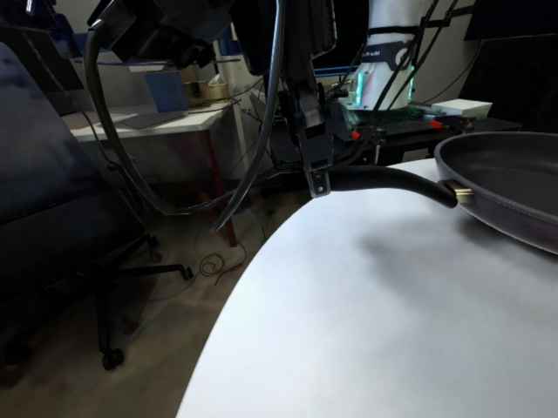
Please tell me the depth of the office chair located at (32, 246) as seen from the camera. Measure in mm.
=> 681 millimetres
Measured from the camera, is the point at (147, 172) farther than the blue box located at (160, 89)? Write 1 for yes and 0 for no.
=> 1
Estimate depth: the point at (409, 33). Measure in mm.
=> 474 millimetres
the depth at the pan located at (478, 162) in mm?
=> 398 millimetres
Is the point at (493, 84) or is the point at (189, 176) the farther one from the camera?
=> The point at (189, 176)
